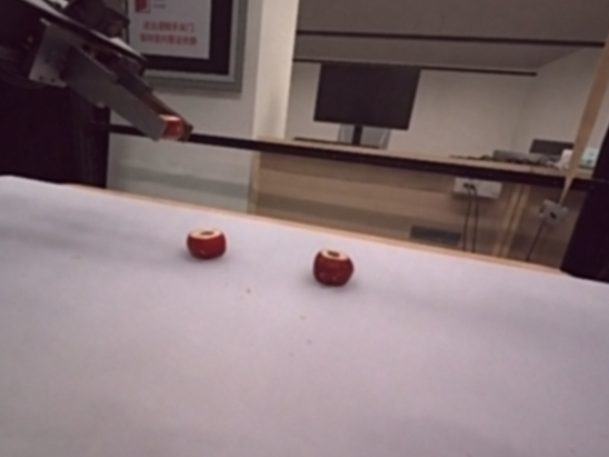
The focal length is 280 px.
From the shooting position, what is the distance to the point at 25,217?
0.247m

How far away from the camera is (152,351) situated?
0.403 ft

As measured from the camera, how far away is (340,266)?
0.203 meters

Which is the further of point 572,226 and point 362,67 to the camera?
point 362,67

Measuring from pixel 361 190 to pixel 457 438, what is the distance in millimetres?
1281

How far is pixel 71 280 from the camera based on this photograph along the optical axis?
0.163 meters

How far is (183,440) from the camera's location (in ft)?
0.299

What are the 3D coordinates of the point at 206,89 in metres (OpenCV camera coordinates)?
(-0.486, -0.676, 1.284)

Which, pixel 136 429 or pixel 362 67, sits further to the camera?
pixel 362 67

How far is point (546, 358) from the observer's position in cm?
16.7

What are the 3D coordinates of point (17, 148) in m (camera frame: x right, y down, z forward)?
(-1.363, -0.381, 1.193)

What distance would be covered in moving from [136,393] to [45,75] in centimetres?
21.2

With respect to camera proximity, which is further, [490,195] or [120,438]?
[490,195]

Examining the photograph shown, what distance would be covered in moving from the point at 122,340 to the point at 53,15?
0.213 meters

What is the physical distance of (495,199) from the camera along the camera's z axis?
1277mm

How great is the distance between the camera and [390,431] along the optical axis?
0.108 metres

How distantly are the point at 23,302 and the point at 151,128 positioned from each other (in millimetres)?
128
